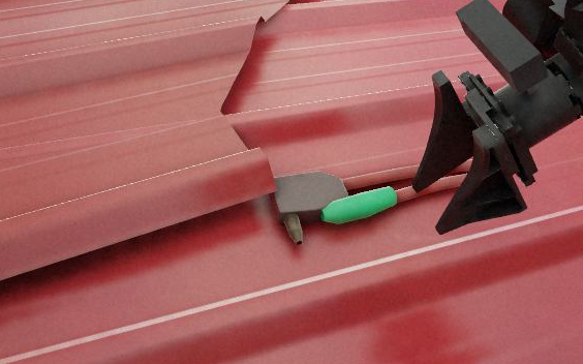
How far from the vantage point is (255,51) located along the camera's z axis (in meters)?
0.922

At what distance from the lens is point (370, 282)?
0.580 metres

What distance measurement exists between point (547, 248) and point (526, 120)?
20.9 cm

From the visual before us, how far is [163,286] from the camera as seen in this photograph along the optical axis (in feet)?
1.966

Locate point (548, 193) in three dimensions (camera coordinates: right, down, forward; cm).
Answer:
(31.2, 1.5, 72.5)

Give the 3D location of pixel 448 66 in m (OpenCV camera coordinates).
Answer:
(0.241, -0.177, 0.925)

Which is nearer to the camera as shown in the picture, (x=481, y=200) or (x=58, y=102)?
(x=481, y=200)

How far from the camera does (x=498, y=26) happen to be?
1.469ft

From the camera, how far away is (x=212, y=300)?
1.935 ft

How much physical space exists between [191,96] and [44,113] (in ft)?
0.543

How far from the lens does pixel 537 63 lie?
16.47 inches

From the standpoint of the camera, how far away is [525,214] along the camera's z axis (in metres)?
0.697

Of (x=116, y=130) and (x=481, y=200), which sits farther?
(x=116, y=130)

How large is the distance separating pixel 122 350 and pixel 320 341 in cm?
16.8

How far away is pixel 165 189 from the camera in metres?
0.621

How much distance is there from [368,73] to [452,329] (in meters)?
0.437

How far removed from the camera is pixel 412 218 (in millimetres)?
682

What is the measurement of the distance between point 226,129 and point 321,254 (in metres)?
0.198

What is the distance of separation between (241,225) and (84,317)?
17.4 centimetres

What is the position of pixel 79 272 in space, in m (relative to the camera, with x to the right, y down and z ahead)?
(-0.198, 0.084, 0.607)
